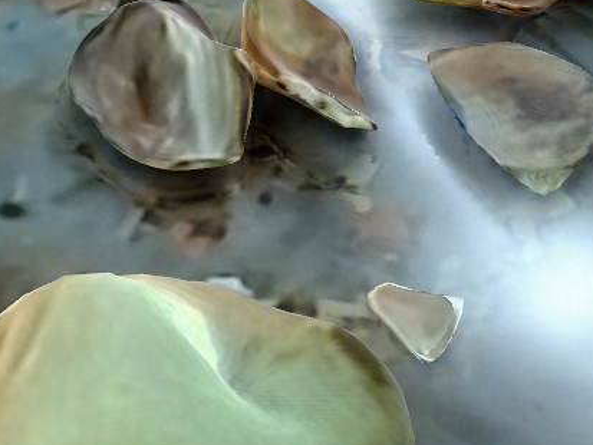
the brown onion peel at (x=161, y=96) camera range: 0.270 metres.
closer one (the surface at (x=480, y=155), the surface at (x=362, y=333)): The surface at (x=362, y=333).
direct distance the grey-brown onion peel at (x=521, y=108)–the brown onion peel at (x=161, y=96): 0.134 metres.
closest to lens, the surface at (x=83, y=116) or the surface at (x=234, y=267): The surface at (x=234, y=267).
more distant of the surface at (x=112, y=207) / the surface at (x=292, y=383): The surface at (x=112, y=207).
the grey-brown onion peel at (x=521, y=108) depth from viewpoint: 0.267 metres.
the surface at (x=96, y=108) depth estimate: 0.259 metres.
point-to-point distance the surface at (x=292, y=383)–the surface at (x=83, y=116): 0.175 metres.
